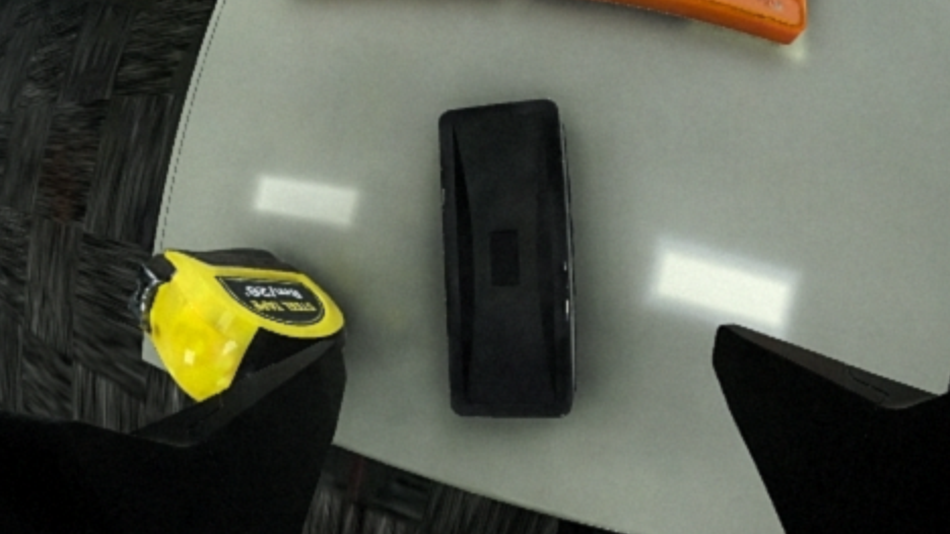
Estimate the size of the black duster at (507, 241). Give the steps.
True size ≈ 12.2 cm
Opposite edges: (502, 103), (515, 418)
Size in pixels = √((515 − 502)² + (418 − 103)²) = 315 px
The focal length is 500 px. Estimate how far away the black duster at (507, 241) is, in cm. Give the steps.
Distance from the camera = focal length × true size / size in pixels = 500 × 12.2 / 315 = 19.4 cm
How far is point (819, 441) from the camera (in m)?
0.07
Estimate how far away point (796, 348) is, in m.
0.08
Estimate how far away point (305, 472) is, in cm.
8.9
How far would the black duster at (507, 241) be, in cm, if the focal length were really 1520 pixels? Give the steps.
Distance from the camera = focal length × true size / size in pixels = 1520 × 12.2 / 315 = 58.9 cm
